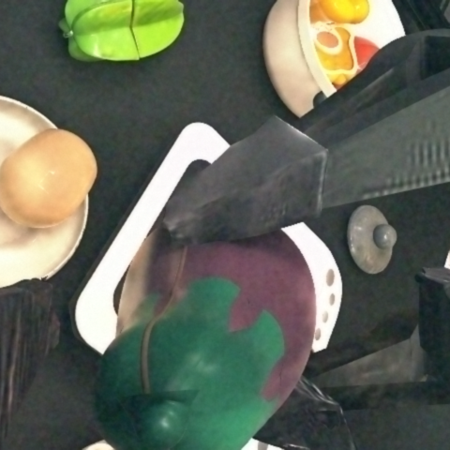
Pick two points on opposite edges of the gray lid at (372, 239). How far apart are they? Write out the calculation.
True size ~ 3.9 cm
Edges: (347, 232), (392, 246)
Size in pixels = sqrt((392 - 347)**2 + (246 - 232)**2) = 47 px
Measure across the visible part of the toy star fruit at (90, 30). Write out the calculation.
True size ~ 3.7 cm
Edges: (63, 31), (130, 29)
Size in pixels = sqrt((130 - 63)**2 + (31 - 29)**2) = 67 px
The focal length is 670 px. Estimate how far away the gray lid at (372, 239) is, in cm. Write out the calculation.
Depth = focal length * true size / size in pixels = 670 * 3.9 / 47 = 55.6 cm
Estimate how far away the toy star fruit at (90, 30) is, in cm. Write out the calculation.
Depth = focal length * true size / size in pixels = 670 * 3.7 / 67 = 37.0 cm
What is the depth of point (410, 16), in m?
0.649
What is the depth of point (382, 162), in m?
0.120
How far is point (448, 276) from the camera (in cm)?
11.1
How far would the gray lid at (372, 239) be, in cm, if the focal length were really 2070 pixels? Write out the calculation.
Depth = focal length * true size / size in pixels = 2070 * 3.9 / 47 = 171.8 cm
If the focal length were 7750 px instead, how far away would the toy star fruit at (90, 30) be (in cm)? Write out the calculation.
Depth = focal length * true size / size in pixels = 7750 * 3.7 / 67 = 428.0 cm
